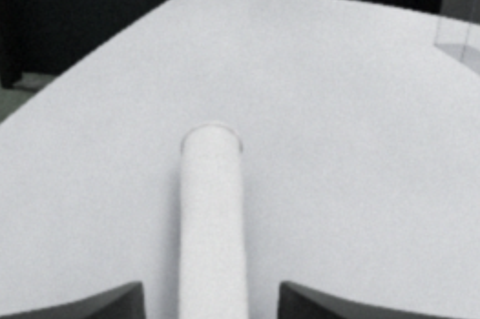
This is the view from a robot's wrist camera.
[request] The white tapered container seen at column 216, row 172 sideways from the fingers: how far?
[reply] right 0.002 m
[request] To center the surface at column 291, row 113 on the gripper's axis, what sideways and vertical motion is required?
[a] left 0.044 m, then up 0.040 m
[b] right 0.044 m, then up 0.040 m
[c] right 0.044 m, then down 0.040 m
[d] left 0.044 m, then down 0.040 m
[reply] b
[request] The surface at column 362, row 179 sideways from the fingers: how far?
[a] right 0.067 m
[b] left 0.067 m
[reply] a
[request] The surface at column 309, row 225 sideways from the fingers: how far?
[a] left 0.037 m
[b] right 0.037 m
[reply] b
